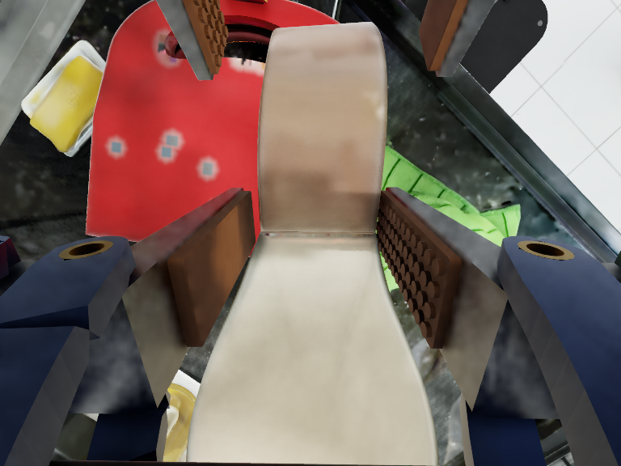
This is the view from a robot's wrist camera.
Input: Need the vertical delta between the gripper's pointing axis and the yellow sponge in end-effector coordinates.
Output: 5.5 centimetres up
Input: distance left right from fingers to the yellow sponge?
Output: 23.3 centimetres left
Input: Say the depth of the yellow sponge.
Output: 26.1 centimetres
